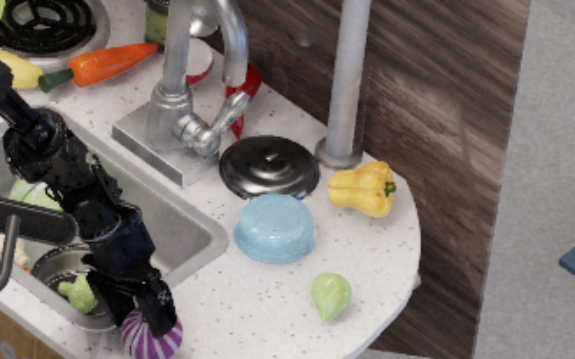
The orange carrot at (x=106, y=63) is how far from the camera?
=> 4.56 m
i need the depth for the blue bowl at (x=260, y=235)
=> 4.41 m
Point (x=102, y=35) is how far from the camera?
=> 4.61 m
Say the depth of the faucet handle at (x=205, y=133).
=> 4.46 m
